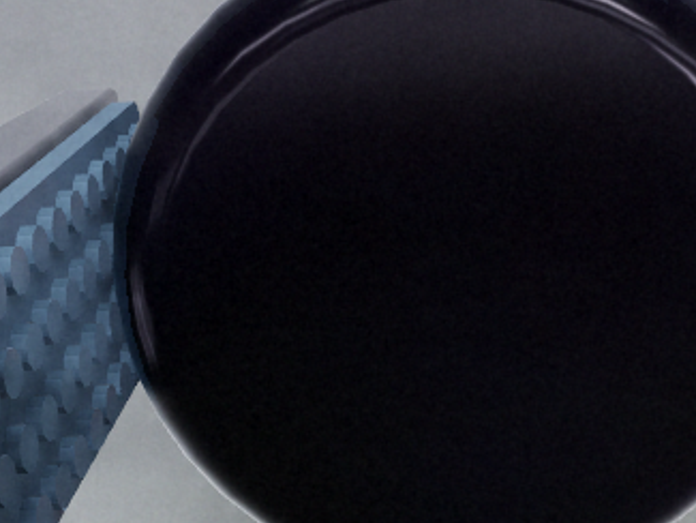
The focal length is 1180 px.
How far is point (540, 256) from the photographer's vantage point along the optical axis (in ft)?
0.297

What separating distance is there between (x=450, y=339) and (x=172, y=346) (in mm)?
22

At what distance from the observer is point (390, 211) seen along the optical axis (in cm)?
9.0

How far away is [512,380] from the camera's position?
0.094 m

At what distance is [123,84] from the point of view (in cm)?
20.5

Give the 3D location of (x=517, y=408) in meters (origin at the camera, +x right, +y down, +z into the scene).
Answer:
(0.014, 0.012, 0.095)

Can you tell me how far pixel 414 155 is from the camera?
0.089 meters

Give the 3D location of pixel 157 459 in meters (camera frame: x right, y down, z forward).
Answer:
(-0.043, 0.046, 0.279)

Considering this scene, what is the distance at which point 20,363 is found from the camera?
0.077 meters

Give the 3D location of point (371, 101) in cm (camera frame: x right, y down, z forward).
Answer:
(0.2, -1.2, 8.8)

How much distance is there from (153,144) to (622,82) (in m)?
0.035

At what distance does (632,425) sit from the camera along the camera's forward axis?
0.095 metres

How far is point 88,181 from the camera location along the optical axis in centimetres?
9.3

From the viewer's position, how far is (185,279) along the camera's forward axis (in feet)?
0.308
